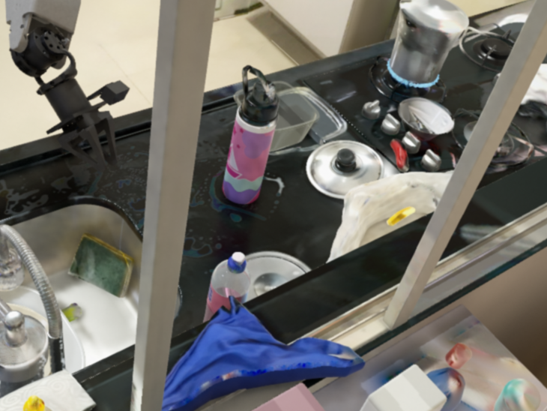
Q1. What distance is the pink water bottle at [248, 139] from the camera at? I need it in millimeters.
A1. 1254 mm

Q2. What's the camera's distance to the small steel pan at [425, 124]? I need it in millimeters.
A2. 1603 mm

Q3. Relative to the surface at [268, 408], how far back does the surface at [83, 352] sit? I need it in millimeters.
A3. 516 mm

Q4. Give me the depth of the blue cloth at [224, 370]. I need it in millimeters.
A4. 774 mm

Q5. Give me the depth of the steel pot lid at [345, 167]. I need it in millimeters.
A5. 1433 mm

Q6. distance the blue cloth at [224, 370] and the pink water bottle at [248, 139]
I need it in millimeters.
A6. 561 mm

